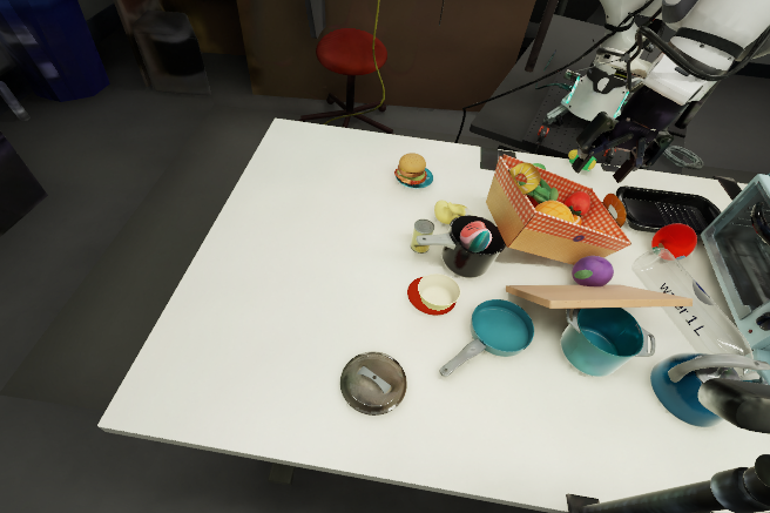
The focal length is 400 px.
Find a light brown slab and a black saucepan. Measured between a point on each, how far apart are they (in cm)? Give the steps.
Light brown slab: at (539, 294), depth ≈ 72.5 cm
Black saucepan: at (457, 256), depth ≈ 80.8 cm
Gap across the image ≈ 14.9 cm
Depth gap = 80.8 − 72.5 = 8.3 cm
Distance = √(gap across the image² + depth gap²) = √(14.9² + 8.3²) = 17.1 cm
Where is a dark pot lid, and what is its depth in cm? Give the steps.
Position in the image: (364, 373)
Edges: (350, 360), (396, 406)
Apparent span = √((396 − 350)² + (406 − 360)²) = 65 px
Actual span ≈ 11.2 cm
Distance from the camera = focal length × actual span / apparent span = 400 × 11.2 / 65 = 68.9 cm
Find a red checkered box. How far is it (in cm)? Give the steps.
Position in the image: (517, 204)
Edges: (488, 194), (631, 244)
Apparent span = √((631 − 488)² + (244 − 194)²) = 151 px
Actual span ≈ 29.8 cm
Distance from the camera = focal length × actual span / apparent span = 400 × 29.8 / 151 = 78.9 cm
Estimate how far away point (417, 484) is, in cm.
59.6
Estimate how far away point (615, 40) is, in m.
1.114
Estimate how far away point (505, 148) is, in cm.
242.5
